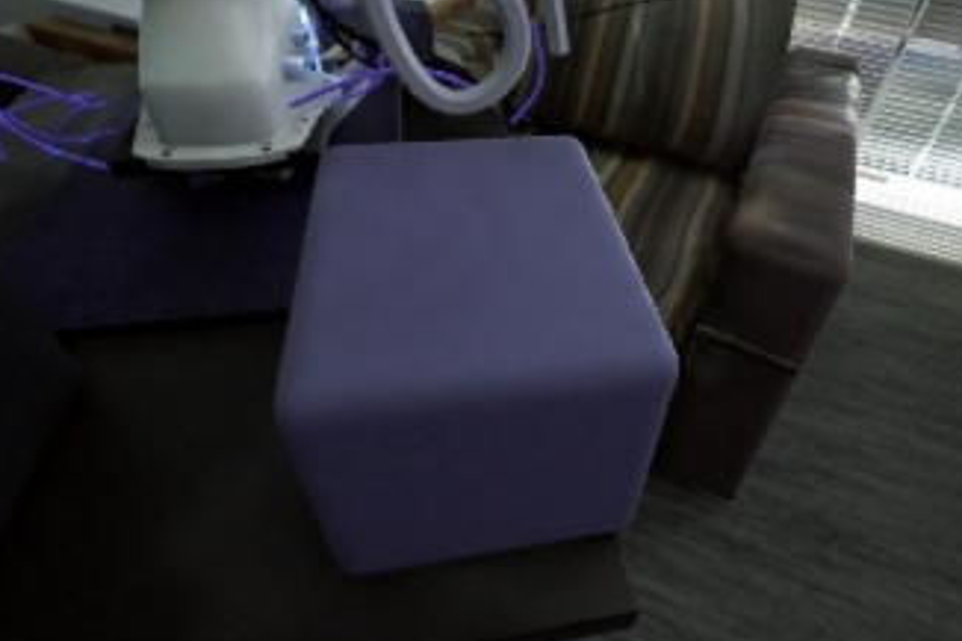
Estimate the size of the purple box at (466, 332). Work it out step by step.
True size ≈ 22.9 cm
Endpoints: (433, 142), (504, 549)
Size in the image = √((504 − 433)² + (549 − 142)²) = 413 px
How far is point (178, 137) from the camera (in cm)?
50.5
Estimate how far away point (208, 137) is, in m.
0.507
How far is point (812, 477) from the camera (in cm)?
120.3
